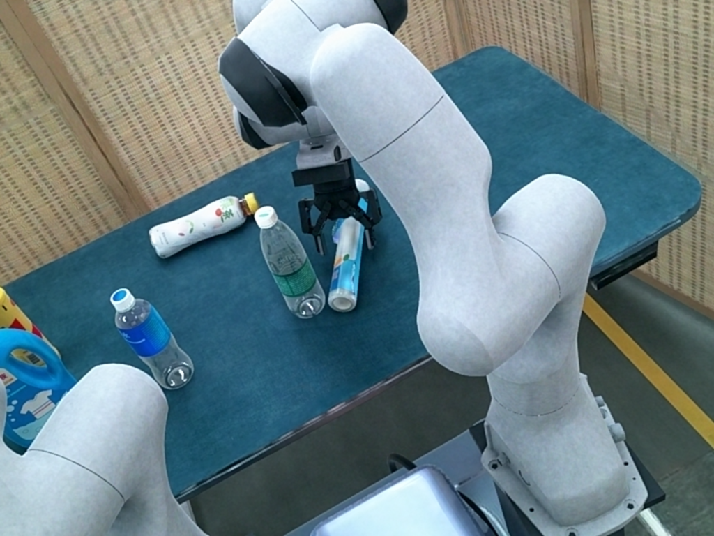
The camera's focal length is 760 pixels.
The camera sees the clear bottle located at (x=312, y=299) at a depth of 4.2 feet.
The white bottle located at (x=177, y=240) has a depth from the camera of 4.9 feet.
The camera sees the point at (x=275, y=187) at a depth of 5.2 feet.
